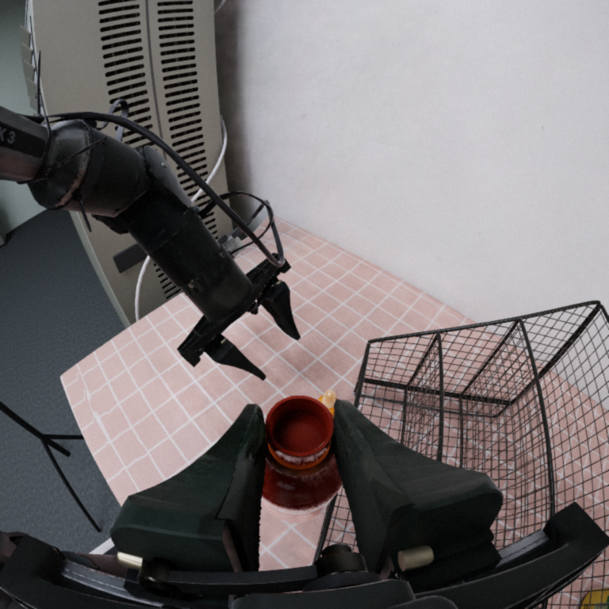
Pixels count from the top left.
In this image, which is closer: the black wire container @ (457, 396) or the spot at pixel (508, 300)?

black wire container @ (457, 396)

Please compare the spot at pixel (109, 453) and the spot at pixel (294, 128) and say which is nearer to the camera.

spot at pixel (109, 453)

What depth does the camera see the spot at pixel (301, 353) at, in inches? Number only.

17.6

How far would I have to move to get from the black wire container @ (457, 396) to the spot at pixel (500, 93) in a straight line, in inches? Number only.

16.1

Who is nearer to the camera, the spot at pixel (293, 361) or the spot at pixel (188, 434)?

spot at pixel (188, 434)

4 inches — is the spot at pixel (500, 93) closer than that to the camera?

no

